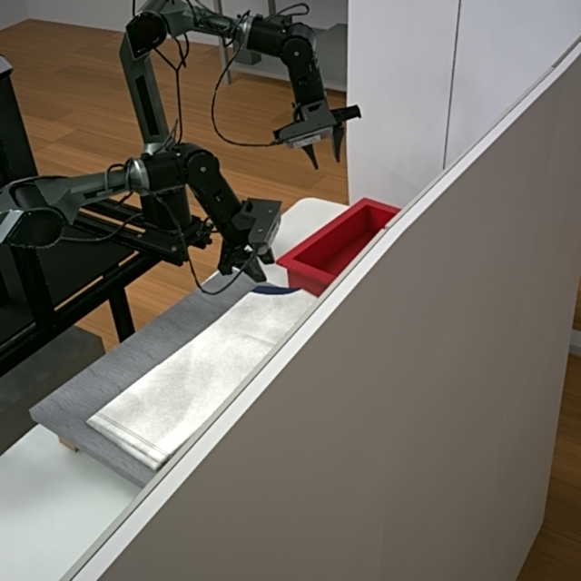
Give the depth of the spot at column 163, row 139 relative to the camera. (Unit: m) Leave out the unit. 1.53
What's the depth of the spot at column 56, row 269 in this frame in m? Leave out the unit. 1.66
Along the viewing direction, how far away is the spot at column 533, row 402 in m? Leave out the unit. 1.49
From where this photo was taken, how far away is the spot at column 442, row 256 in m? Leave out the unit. 0.80
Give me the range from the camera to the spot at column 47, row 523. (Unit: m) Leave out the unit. 1.16
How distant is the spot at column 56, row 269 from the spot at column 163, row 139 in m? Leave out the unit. 0.36
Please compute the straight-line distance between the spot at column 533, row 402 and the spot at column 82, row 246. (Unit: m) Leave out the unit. 0.96
